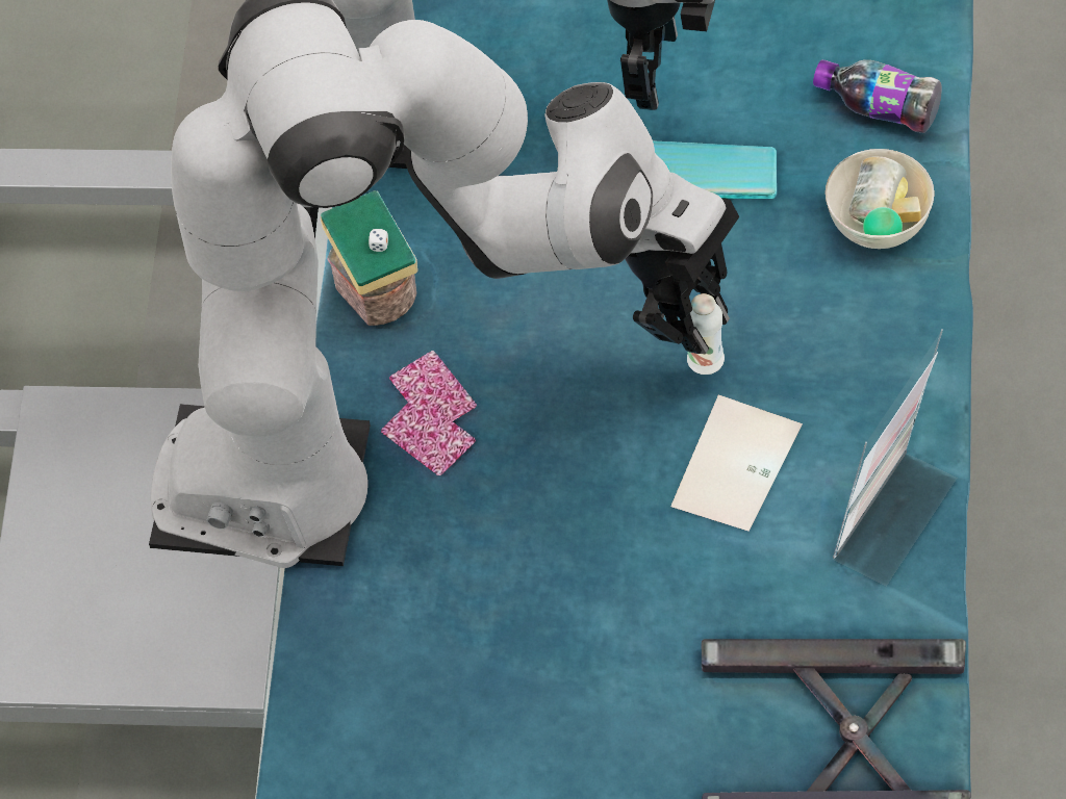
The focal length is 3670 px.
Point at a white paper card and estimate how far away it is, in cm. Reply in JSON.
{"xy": [754, 456], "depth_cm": 379.0}
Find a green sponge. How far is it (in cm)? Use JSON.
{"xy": [387, 268], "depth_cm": 381.6}
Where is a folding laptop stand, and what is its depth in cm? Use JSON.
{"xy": [792, 653], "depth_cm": 365.0}
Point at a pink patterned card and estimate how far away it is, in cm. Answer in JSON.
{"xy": [434, 372], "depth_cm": 386.7}
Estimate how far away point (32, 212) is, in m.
4.898
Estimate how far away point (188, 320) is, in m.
4.791
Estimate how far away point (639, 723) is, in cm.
363.7
